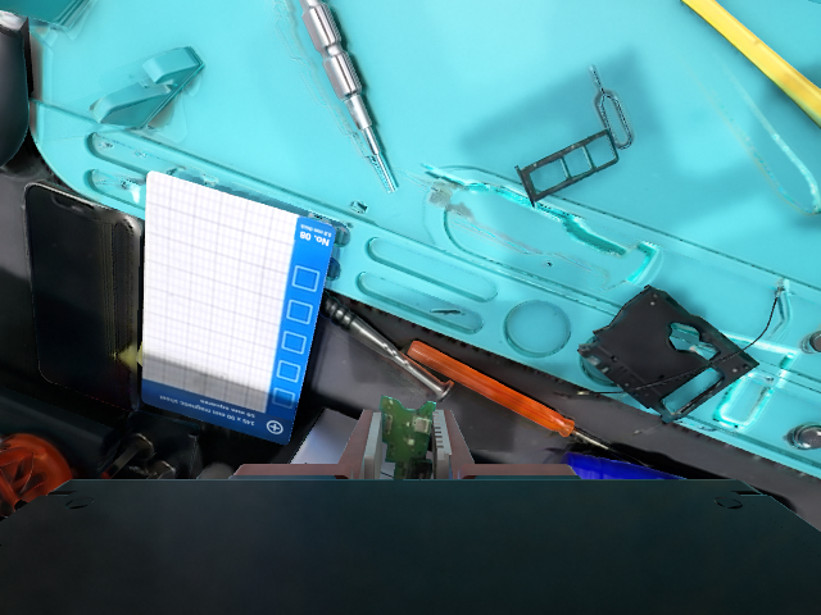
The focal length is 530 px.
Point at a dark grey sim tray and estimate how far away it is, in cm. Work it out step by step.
Position in the image: (581, 145)
Opposite edges: (562, 148), (576, 183)
Apparent span = sqrt((576 - 562)^2 + (183 - 148)^2) = 38 px
Physical span: about 1.6 cm
Depth = focal length * physical span / apparent span = 530 * 1.6 / 38 = 22.3 cm
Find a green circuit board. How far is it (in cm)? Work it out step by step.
Position in the image: (403, 451)
Opposite edges: (382, 436), (429, 439)
Apparent span = sqrt((429 - 382)^2 + (439 - 436)^2) = 47 px
Physical span: about 1.7 cm
Depth = focal length * physical span / apparent span = 530 * 1.7 / 47 = 19.2 cm
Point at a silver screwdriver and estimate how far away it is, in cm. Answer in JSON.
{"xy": [334, 53], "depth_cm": 22.4}
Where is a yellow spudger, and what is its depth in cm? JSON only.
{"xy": [712, 10], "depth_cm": 19.6}
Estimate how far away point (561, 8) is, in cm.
21.0
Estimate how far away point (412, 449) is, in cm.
19.2
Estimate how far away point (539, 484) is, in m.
0.106
